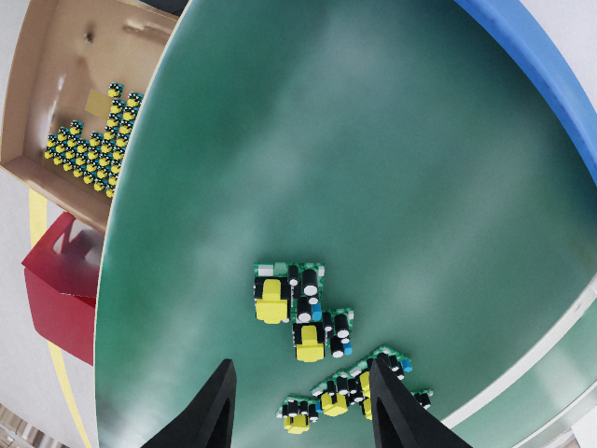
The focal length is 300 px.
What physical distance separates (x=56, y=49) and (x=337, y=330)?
2.505ft

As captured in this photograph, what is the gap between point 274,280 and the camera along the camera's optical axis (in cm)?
14.2

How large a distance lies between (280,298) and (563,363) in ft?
1.264

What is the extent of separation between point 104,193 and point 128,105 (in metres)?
0.228

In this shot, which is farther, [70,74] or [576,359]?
[70,74]

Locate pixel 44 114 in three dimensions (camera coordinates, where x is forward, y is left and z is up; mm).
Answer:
(488, 604, 260)

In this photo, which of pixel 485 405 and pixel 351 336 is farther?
pixel 485 405

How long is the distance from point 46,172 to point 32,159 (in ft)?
0.229

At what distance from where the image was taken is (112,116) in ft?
1.659

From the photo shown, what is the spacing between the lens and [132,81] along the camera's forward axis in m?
0.479

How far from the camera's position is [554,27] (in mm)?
83

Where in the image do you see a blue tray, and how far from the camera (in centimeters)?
(552, 82), 7.1 centimeters

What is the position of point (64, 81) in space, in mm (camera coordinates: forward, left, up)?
(460, 518, 315)

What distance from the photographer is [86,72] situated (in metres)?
0.458

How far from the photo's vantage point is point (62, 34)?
0.406 metres

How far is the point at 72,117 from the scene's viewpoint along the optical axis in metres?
0.500

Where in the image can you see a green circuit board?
(304, 288)

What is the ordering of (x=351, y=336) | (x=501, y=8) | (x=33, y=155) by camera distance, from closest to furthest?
(x=501, y=8), (x=351, y=336), (x=33, y=155)

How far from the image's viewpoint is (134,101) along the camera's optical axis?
483mm
